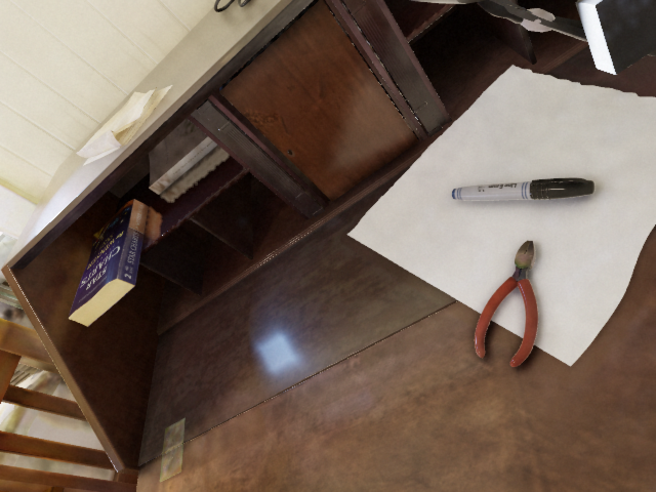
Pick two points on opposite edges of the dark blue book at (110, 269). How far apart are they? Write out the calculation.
Physical span ≈ 20.5 cm
Endpoints: (95, 319), (132, 199)
Span in pixels = √((132 − 95)² + (319 − 199)²) = 126 px
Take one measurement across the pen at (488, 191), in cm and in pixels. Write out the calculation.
Physical span ≈ 8.3 cm
Endpoints: (452, 192), (529, 190)
Span in pixels = √((529 − 452)² + (192 − 190)²) = 77 px
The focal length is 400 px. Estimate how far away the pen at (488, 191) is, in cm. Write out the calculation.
Depth = focal length × physical span ÷ span in pixels = 400 × 8.3 ÷ 77 = 43.1 cm
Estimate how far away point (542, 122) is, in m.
0.448
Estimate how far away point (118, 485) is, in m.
0.924
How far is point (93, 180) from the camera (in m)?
0.507
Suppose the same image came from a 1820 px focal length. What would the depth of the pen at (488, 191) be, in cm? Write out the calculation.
Depth = focal length × physical span ÷ span in pixels = 1820 × 8.3 ÷ 77 = 196.2 cm
